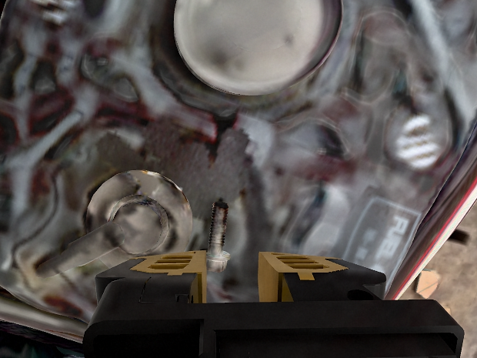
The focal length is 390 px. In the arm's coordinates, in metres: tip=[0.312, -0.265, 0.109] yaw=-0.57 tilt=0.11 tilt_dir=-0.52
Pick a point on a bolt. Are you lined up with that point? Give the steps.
Bolt: pixel (217, 264)
Going straight down, the gripper lands at: (229, 259)
Offset right in the image: about -0.005 m
Offset up in the image: about -0.001 m
Image right, in the arm's axes = (cos(yaw), sin(yaw)) = (cos(-0.57), sin(-0.57)) = (0.842, -0.540)
Image up, in the arm's axes = (-sin(yaw), cos(yaw)) = (0.540, 0.842)
Move = offset right * image right + offset up * image up = -0.005 * (0.842, -0.540) + (-0.001) * (0.540, 0.842) = (-0.005, 0.002) m
Goal = tip + move = (0.312, -0.265) + (-0.005, 0.002) = (0.307, -0.263) m
Length of the move = sqrt((-0.005)^2 + 0.002^2) = 0.005 m
Lined up (within 0.02 m)? 0.005 < 0.02, so yes
